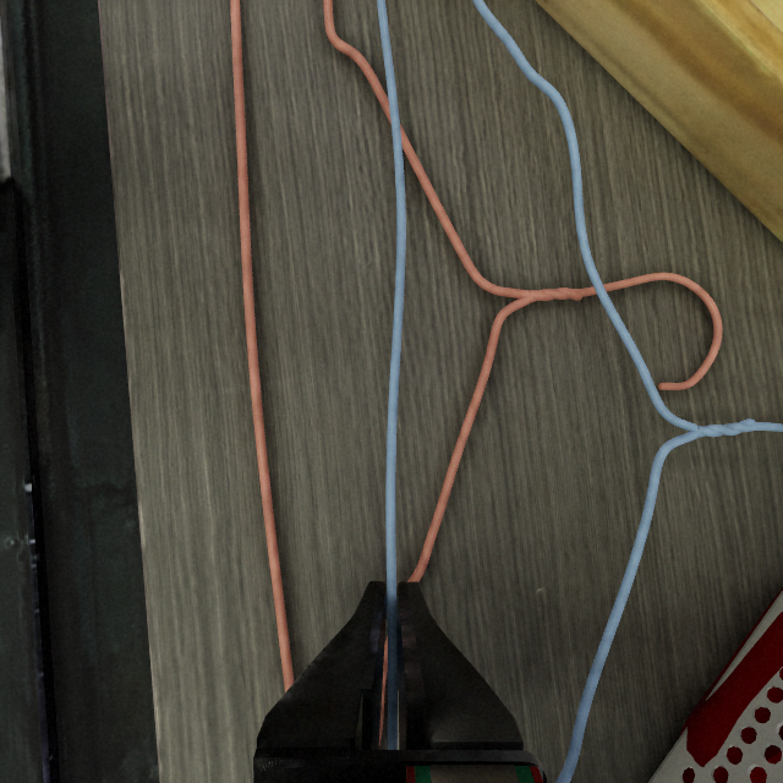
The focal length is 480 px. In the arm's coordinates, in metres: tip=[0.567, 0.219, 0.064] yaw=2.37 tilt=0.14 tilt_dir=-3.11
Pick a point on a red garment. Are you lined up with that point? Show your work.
Red garment: pixel (726, 708)
Where the gripper would land: (384, 588)
Gap right in the image ≈ 0.149 m
Gap up in the image ≈ -0.050 m
Image right, in the arm's axes = (cos(yaw), sin(yaw)) = (cos(2.37), sin(2.37)) = (-0.717, 0.697)
Image up, in the arm's axes = (-sin(yaw), cos(yaw)) = (-0.697, -0.717)
Move = gap right * image right + gap up * image up = 0.149 * (-0.717, 0.697) + (-0.050) * (-0.697, -0.717) = (-0.072, 0.140) m
Goal = tip + move = (0.567, 0.219) + (-0.072, 0.140) = (0.495, 0.359) m
Length of the move = sqrt((-0.072)^2 + 0.140^2) = 0.157 m
Lined up (within 0.02 m)? 0.157 >= 0.02, so no
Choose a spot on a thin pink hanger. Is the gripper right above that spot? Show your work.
Thin pink hanger: pixel (253, 373)
Where the gripper would land: (384, 588)
Gap right in the image ≈ -0.057 m
Gap up in the image ≈ 0.096 m
Image right, in the arm's axes = (cos(yaw), sin(yaw)) = (cos(2.37), sin(2.37)) = (-0.717, 0.697)
Image up, in the arm's axes = (-sin(yaw), cos(yaw)) = (-0.697, -0.717)
Move = gap right * image right + gap up * image up = -0.057 * (-0.717, 0.697) + 0.096 * (-0.697, -0.717) = (-0.026, -0.109) m
Goal = tip + move = (0.567, 0.219) + (-0.026, -0.109) = (0.541, 0.110) m
Length of the move = sqrt((-0.026)^2 + (-0.109)^2) = 0.112 m
Lined up (within 0.02 m)? 0.112 >= 0.02, so no
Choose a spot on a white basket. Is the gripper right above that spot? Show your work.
White basket: pixel (667, 775)
Where the gripper would land: (384, 588)
Gap right in the image ≈ 0.126 m
Gap up in the image ≈ -0.082 m
Image right, in the arm's axes = (cos(yaw), sin(yaw)) = (cos(2.37), sin(2.37)) = (-0.717, 0.697)
Image up, in the arm's axes = (-sin(yaw), cos(yaw)) = (-0.697, -0.717)
Move = gap right * image right + gap up * image up = 0.126 * (-0.717, 0.697) + (-0.082) * (-0.697, -0.717) = (-0.033, 0.147) m
Goal = tip + move = (0.567, 0.219) + (-0.033, 0.147) = (0.534, 0.366) m
Length of the move = sqrt((-0.033)^2 + 0.147^2) = 0.151 m
Lined up (within 0.02 m)? 0.151 >= 0.02, so no
